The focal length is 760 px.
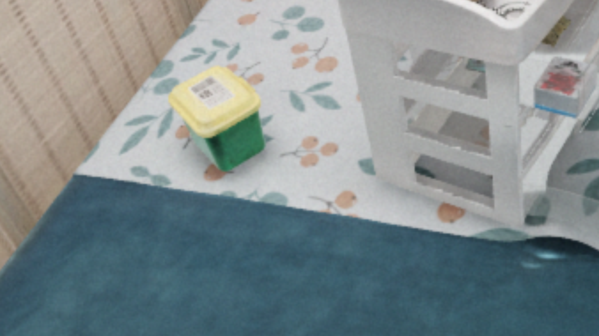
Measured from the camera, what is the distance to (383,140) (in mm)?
686

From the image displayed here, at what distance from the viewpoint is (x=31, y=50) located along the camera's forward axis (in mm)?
1067

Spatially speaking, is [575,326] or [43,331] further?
[43,331]

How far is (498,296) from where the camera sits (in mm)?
620

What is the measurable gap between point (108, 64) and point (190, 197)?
51.7cm

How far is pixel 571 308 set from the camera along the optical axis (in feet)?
1.964

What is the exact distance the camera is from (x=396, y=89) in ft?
2.056

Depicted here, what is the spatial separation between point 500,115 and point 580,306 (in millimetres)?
162

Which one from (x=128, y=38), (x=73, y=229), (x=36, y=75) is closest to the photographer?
(x=73, y=229)

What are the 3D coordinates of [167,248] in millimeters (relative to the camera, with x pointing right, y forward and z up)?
(-126, 732, -76)

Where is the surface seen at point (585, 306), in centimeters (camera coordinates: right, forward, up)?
(22.2, 59.7, -10.7)

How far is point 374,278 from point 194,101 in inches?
10.06

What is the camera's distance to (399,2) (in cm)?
55.1

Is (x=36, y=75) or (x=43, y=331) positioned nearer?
(x=43, y=331)

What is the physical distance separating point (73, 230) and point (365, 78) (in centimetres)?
34.7

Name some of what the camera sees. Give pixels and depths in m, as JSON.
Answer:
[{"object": "green container", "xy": [236, 138], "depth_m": 0.761}, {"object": "white drawer organizer", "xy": [442, 71], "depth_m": 0.597}]

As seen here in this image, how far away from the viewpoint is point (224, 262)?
27.76 inches

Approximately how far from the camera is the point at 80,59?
115.4 centimetres
